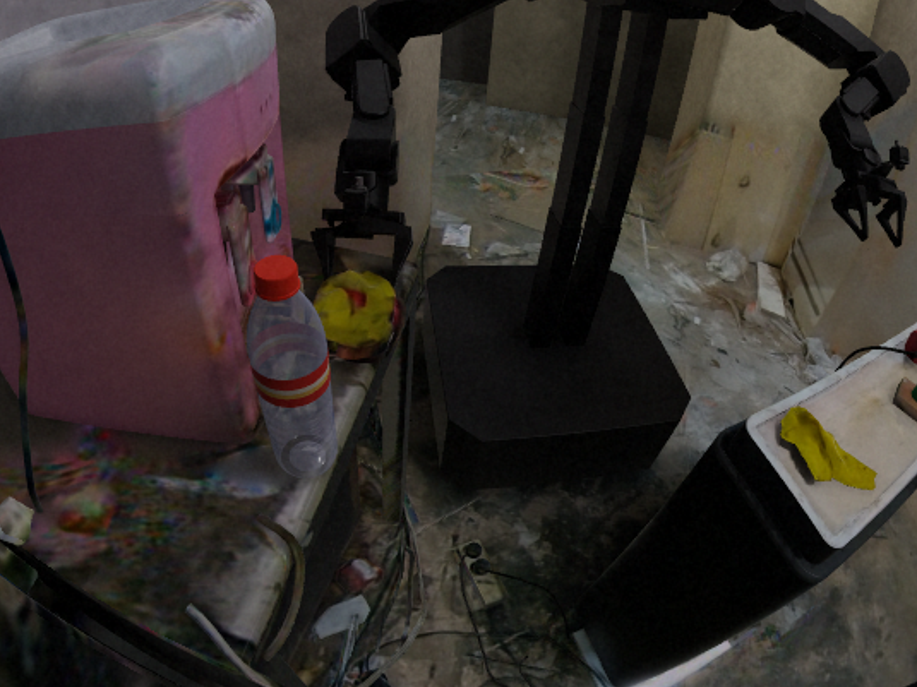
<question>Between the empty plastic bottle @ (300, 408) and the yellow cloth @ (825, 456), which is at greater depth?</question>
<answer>The yellow cloth is the more distant one.</answer>
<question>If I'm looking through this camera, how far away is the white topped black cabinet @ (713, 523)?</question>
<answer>Approximately 573 mm.</answer>
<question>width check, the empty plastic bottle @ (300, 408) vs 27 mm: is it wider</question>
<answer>Yes</answer>
